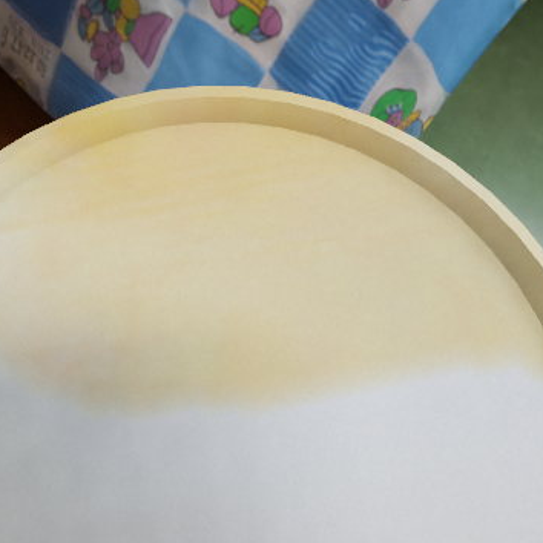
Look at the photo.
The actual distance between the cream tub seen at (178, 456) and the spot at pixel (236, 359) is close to 12 mm.
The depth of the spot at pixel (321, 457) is 38 mm.
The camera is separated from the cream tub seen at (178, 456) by 35 mm.
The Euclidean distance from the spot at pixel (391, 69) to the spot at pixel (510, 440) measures 165 mm.
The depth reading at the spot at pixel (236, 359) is 40 mm.
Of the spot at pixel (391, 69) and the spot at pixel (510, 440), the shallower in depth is the spot at pixel (510, 440).
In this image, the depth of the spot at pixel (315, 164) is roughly 50 mm.
